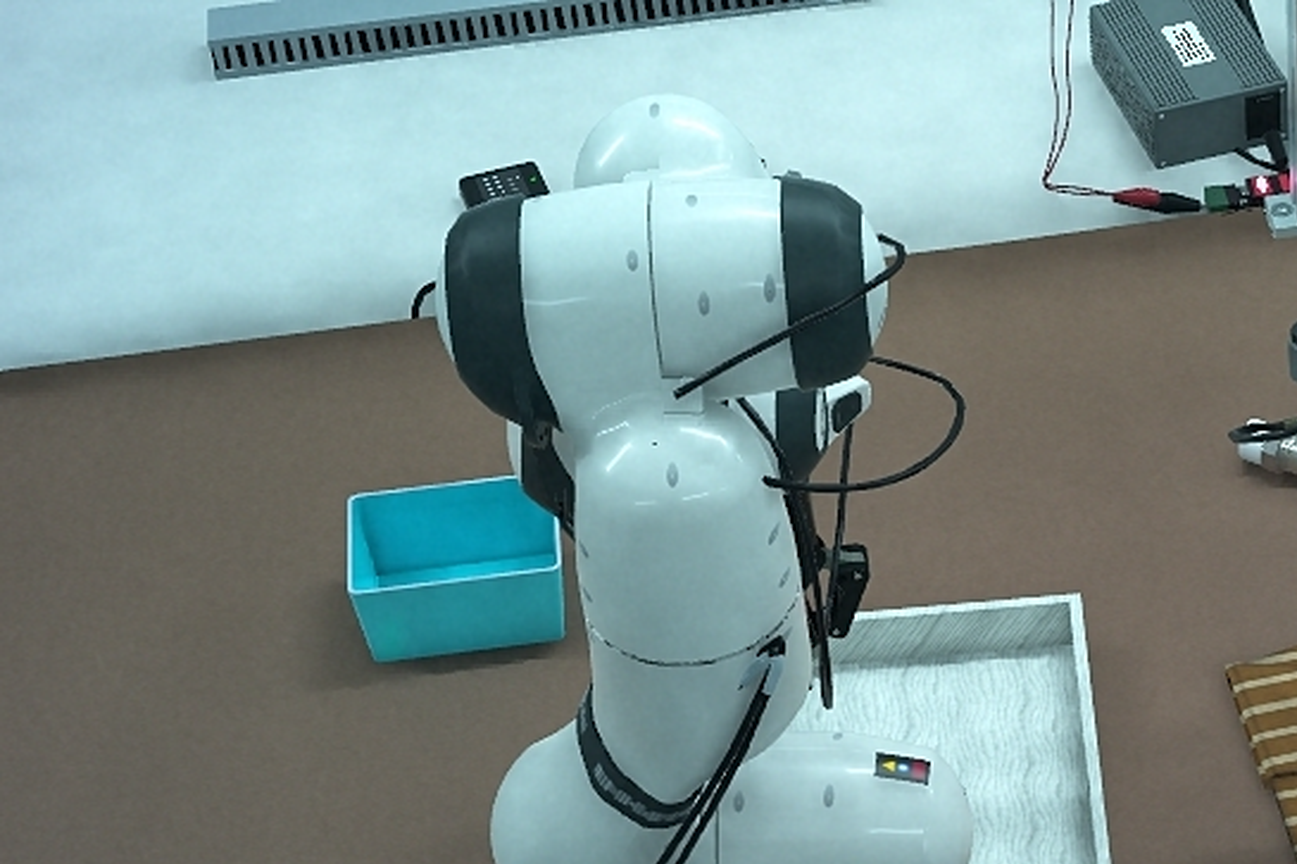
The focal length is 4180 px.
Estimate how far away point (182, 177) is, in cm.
337.1
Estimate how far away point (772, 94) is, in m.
3.438
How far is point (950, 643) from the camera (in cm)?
288.7
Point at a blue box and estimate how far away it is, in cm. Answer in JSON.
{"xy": [486, 531], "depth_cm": 297.1}
